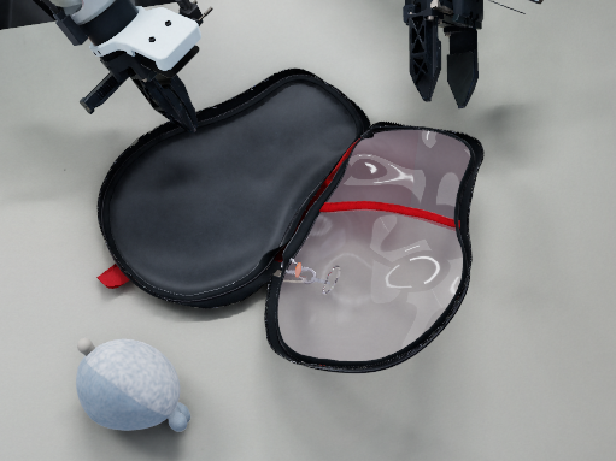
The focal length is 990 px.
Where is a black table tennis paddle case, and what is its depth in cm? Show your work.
Location: (283, 188)
Edges: (126, 148), (468, 283)
Span in the image = √((468 - 126)² + (283 - 148)²) = 368 px
Real span ≈ 33.7 cm
Distance from the camera = focal length · real span / span in the image = 990 · 33.7 / 368 = 90.7 cm
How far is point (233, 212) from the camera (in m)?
0.920
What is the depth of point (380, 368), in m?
0.752
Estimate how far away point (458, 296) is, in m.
0.757
